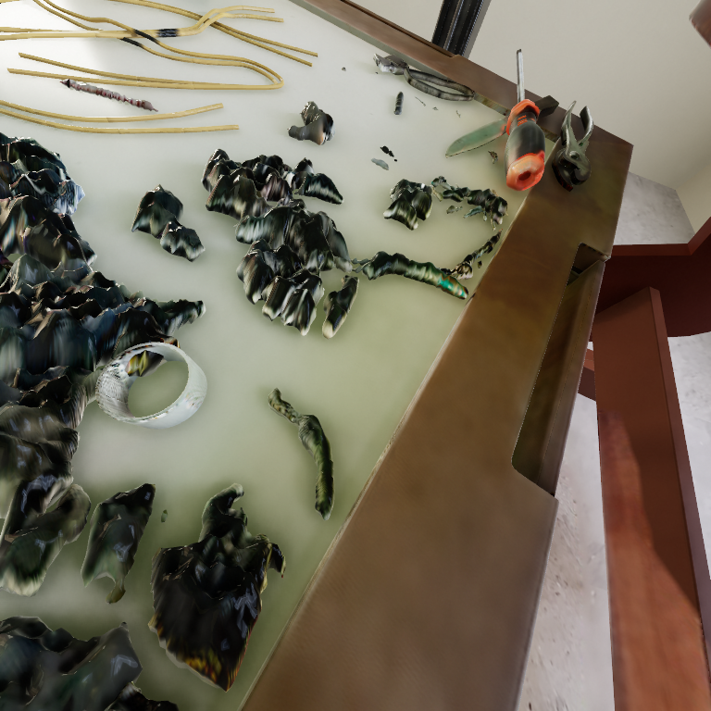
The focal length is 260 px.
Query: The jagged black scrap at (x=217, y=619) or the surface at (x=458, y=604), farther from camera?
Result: surface at (x=458, y=604)
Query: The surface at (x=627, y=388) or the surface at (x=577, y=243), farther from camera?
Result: surface at (x=627, y=388)
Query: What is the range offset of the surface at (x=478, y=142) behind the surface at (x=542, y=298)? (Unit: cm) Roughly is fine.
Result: 9
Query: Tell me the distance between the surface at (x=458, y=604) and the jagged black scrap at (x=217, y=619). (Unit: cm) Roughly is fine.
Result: 9
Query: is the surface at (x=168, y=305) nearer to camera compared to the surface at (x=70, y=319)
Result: No
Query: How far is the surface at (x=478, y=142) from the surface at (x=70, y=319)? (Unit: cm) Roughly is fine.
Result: 37
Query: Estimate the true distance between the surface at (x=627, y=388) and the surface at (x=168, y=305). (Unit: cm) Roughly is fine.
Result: 85
